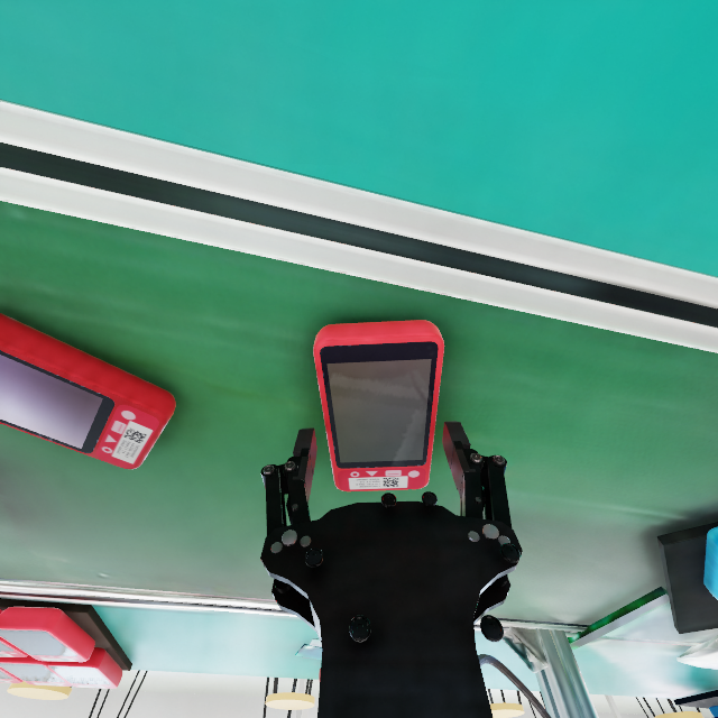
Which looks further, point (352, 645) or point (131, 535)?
point (131, 535)

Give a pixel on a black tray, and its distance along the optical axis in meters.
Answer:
[686, 545], 0.273 meters

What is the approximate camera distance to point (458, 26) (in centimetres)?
10.9

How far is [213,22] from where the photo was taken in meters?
0.108

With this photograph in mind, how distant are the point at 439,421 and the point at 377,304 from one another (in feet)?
0.304

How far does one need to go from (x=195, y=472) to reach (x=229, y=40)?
0.244 meters

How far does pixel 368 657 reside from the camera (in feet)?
0.288

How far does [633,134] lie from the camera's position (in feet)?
0.413

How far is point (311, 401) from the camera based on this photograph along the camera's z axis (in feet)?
0.655

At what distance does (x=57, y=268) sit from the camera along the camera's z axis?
0.152 metres

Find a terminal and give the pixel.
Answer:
(374, 384)

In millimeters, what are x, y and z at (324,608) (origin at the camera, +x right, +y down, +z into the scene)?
(-10, 75, 98)

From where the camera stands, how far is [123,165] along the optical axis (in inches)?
4.91

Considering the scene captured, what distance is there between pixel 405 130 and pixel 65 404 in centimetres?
21.1

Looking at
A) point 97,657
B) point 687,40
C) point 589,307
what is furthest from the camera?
point 97,657

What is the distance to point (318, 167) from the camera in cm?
13.2

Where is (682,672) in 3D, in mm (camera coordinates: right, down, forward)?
(551, 533, 555)

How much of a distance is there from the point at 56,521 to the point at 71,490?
0.056 metres

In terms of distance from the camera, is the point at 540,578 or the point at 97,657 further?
the point at 97,657
